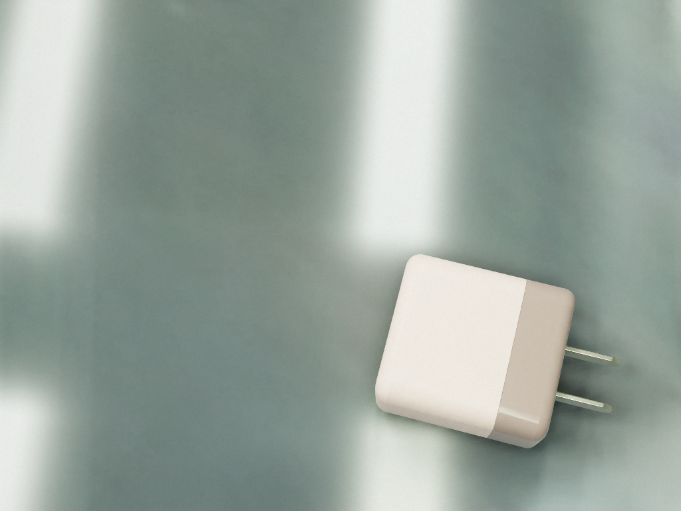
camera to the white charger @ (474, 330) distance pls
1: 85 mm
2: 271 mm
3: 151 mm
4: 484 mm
2
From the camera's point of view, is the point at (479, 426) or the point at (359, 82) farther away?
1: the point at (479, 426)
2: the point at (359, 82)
2
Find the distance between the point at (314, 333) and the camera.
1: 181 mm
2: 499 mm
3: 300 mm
3
